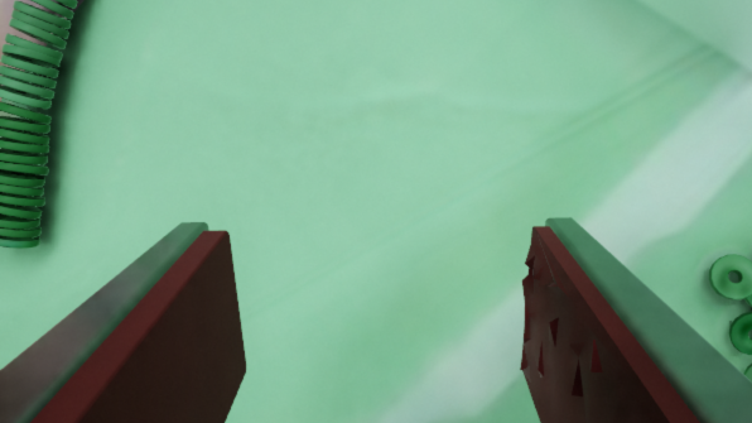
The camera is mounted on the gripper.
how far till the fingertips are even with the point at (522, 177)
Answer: 5.5 cm.
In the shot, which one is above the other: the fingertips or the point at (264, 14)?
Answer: The point at (264, 14) appears above the fingertips in the shot.
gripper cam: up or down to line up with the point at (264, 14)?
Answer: Move the hand up.
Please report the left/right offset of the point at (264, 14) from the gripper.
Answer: 2.5 cm left, approximately.
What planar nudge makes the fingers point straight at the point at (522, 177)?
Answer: Translate 3.1 cm right and 0.3 cm up.
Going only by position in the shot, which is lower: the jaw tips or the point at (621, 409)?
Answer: In the shot, the point at (621, 409) appears lower than the jaw tips.
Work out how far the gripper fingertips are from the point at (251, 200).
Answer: That's about 6.5 cm.
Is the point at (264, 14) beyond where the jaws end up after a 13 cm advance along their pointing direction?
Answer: no
